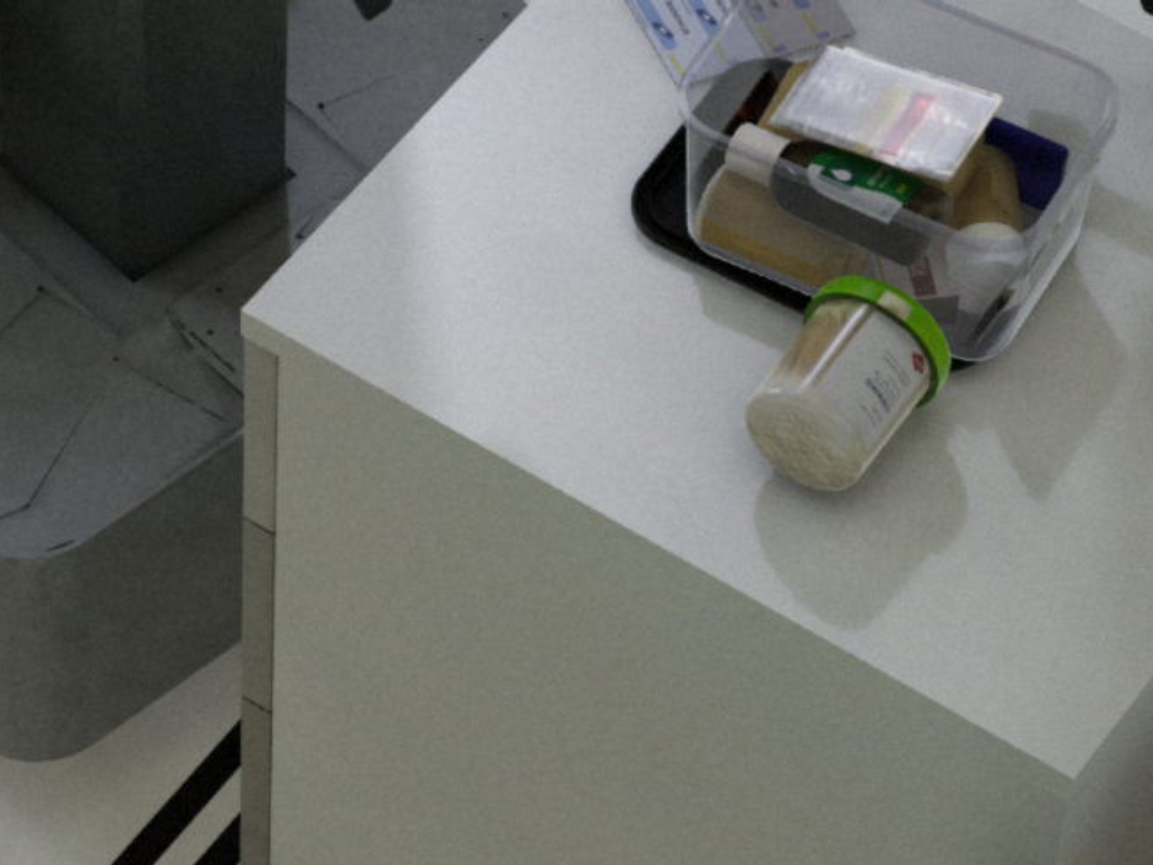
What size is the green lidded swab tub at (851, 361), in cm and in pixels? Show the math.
Actual span: about 8.6 cm
Edge pixels: (780, 471), (894, 318)
Apparent span = sqrt((894 - 780)^2 + (471 - 318)^2) = 191 px
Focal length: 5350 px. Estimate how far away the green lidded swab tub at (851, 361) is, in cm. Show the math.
Distance from the camera = focal length * actual span / apparent span = 5350 * 8.6 / 191 = 240.9 cm
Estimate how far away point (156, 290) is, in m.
2.992
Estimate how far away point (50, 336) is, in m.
2.969
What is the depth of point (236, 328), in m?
2.972
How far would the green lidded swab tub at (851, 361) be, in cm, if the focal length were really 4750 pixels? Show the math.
Distance from the camera = focal length * actual span / apparent span = 4750 * 8.6 / 191 = 213.9 cm
